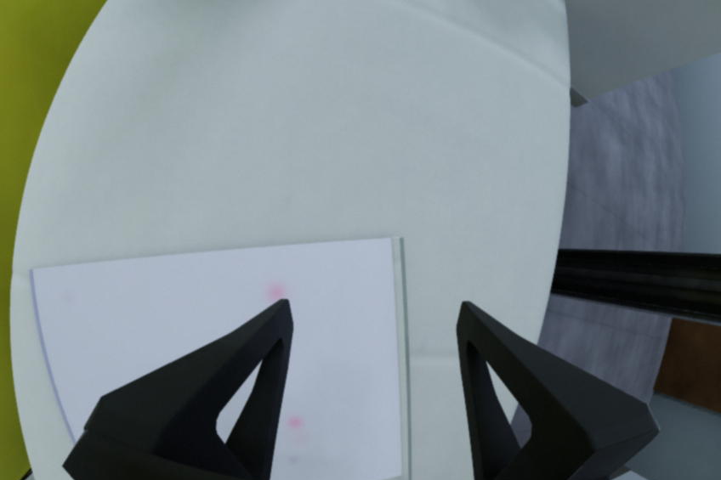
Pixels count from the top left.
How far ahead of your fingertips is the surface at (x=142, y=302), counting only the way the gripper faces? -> Around 48mm.
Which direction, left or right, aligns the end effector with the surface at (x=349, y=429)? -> Left.
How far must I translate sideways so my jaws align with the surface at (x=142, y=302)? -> Left: 160mm.
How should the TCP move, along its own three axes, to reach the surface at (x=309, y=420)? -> Left: 47mm, down: 140mm, forward: 32mm.
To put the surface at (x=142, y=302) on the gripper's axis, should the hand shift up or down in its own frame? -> Down.
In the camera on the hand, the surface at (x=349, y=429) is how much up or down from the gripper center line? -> Down: 155mm.
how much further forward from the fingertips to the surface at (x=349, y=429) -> Around 34mm.
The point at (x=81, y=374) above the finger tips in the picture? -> No.
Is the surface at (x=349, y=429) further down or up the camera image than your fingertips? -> Down.
